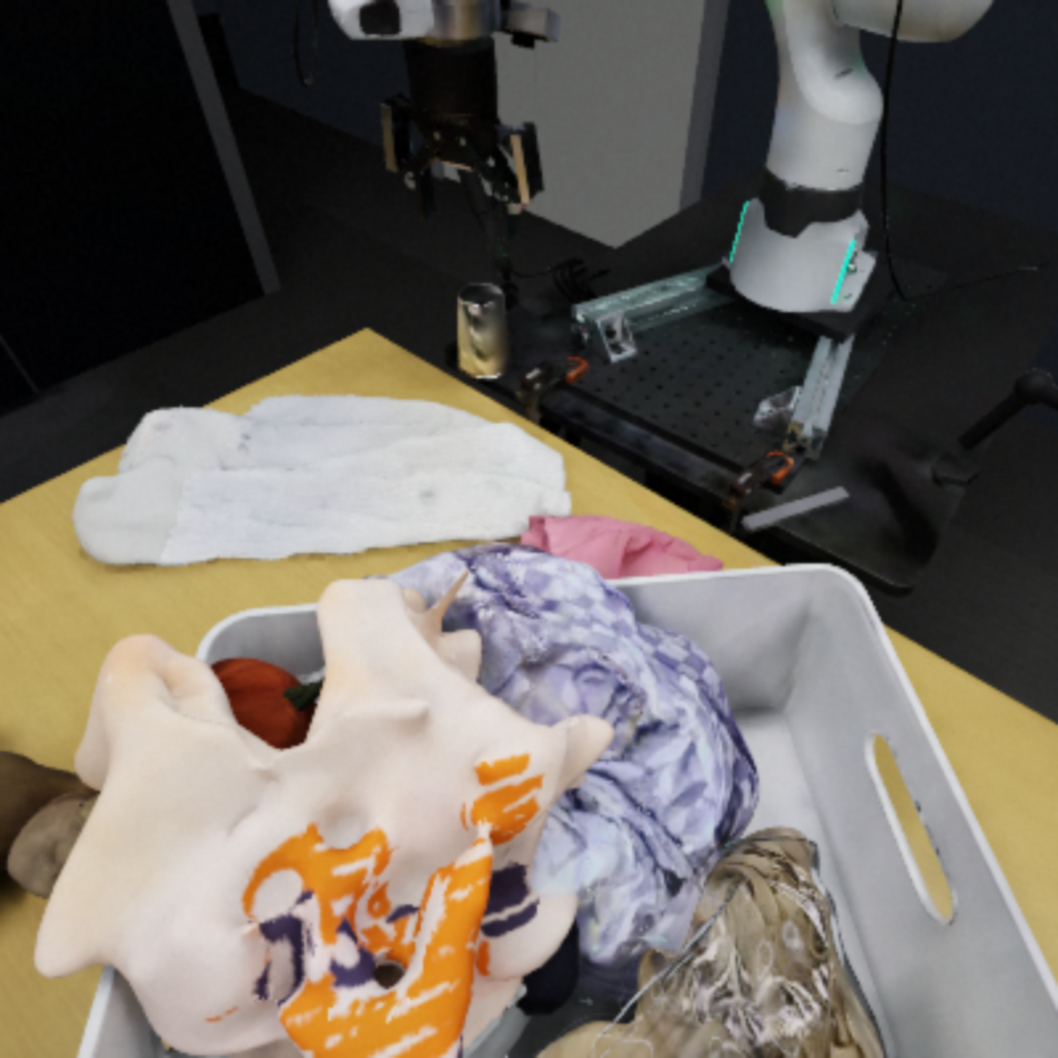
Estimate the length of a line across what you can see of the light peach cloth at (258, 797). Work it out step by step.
Real size ≈ 20.5 cm
Opposite edges: (74, 759), (533, 854)
Size in pixels = √((533 - 74)² + (854 - 759)²) = 469 px
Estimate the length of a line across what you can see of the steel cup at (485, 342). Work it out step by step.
Real size ≈ 10.4 cm
Opposite edges: (485, 283), (485, 378)
Size in pixels = 378 - 283 = 95 px
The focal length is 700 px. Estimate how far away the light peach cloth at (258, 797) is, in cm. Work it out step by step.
Distance = focal length × real size / size in pixels = 700 × 20.5 / 469 = 30.6 cm
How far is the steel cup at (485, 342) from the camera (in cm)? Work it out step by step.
Distance = focal length × real size / size in pixels = 700 × 10.4 / 95 = 76.6 cm
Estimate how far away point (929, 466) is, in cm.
77.4
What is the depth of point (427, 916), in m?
0.265
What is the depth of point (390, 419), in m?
0.742
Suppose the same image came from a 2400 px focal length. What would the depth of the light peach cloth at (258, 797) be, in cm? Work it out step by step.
Distance = focal length × real size / size in pixels = 2400 × 20.5 / 469 = 104.9 cm
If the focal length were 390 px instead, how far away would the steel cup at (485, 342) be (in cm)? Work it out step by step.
Distance = focal length × real size / size in pixels = 390 × 10.4 / 95 = 42.7 cm
